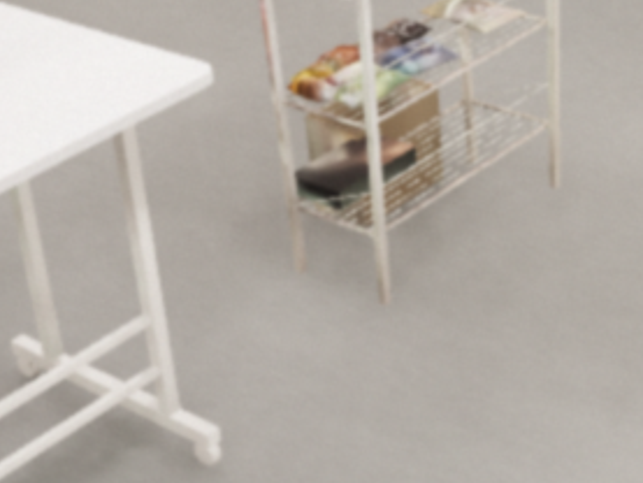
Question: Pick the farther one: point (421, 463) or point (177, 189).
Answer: Point (177, 189).

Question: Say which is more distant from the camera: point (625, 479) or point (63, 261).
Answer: Point (63, 261).

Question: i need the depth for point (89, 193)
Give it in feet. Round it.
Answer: 13 feet.

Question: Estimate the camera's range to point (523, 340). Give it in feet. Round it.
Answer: 11 feet.

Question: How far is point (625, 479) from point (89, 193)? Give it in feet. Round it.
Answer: 5 feet.

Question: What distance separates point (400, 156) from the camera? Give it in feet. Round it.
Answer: 12 feet.

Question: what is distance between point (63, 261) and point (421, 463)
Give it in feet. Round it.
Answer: 4 feet.

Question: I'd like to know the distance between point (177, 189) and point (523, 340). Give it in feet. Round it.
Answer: 4 feet.

